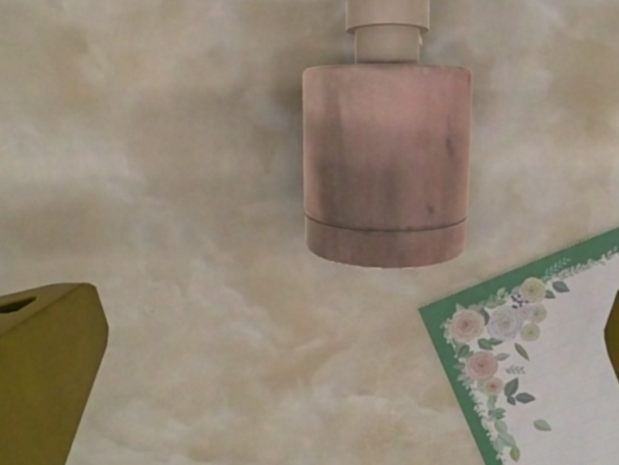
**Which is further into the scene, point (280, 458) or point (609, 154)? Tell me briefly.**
My answer is point (280, 458).

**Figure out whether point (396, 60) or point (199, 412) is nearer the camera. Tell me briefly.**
Point (396, 60) is closer.

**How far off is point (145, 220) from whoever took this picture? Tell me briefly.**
Estimated at 9.4 inches.

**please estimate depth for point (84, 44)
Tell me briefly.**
Maybe 8.5 inches.

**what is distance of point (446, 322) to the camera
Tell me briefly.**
9.5 inches, roughly.

